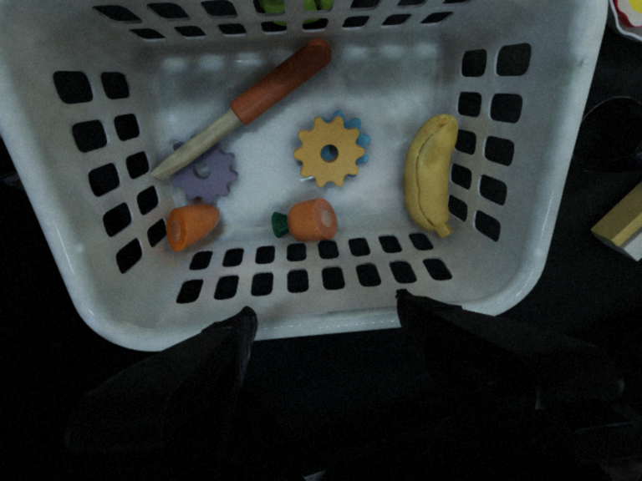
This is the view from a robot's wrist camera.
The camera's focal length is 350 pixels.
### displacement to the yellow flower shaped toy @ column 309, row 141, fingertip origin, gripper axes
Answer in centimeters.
left 0.2 / up 5.2 / forward 13.1

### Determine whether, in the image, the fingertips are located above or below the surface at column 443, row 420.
above

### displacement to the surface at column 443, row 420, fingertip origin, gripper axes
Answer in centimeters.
right 14.9 / down 26.5 / forward 14.3

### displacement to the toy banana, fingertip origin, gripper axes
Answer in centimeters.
right 7.9 / up 1.6 / forward 12.3

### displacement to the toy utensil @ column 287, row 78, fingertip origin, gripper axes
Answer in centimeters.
left 1.6 / up 9.3 / forward 13.1

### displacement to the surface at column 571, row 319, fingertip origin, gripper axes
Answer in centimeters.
right 27.9 / down 14.2 / forward 16.1

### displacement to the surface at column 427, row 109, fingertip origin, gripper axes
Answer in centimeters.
right 9.0 / up 7.1 / forward 15.3

